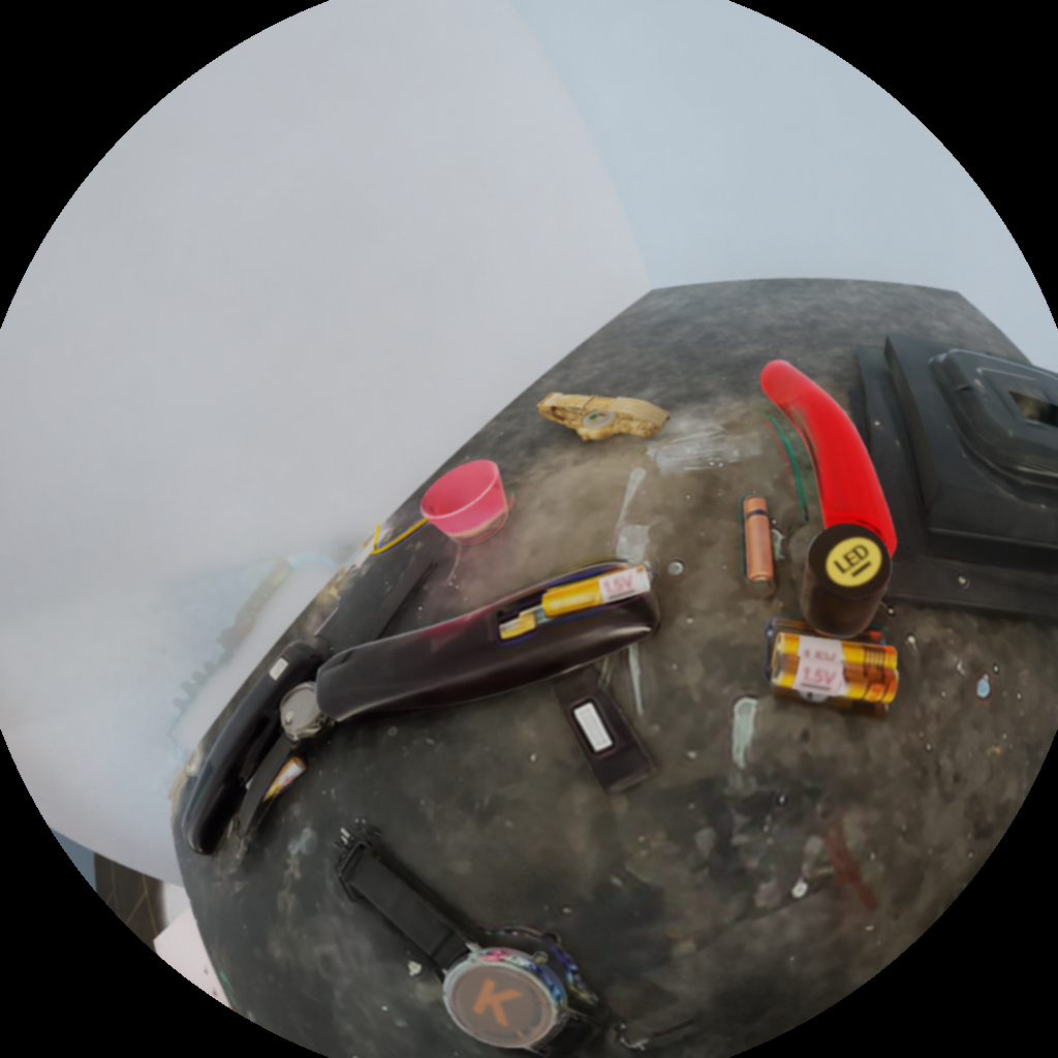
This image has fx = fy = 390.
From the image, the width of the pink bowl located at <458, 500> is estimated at five centimetres.
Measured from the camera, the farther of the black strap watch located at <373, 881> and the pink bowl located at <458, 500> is the pink bowl.
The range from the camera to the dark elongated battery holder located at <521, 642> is fifteen centimetres.
